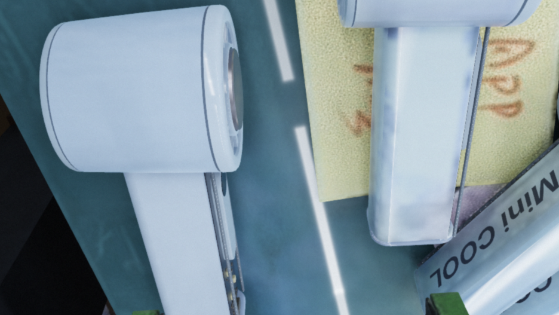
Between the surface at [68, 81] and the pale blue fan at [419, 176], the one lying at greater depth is the pale blue fan at [419, 176].
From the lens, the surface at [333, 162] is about 24.9 cm away.
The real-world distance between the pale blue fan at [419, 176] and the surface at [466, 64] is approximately 4.9 cm.
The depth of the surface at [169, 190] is 21.0 cm.
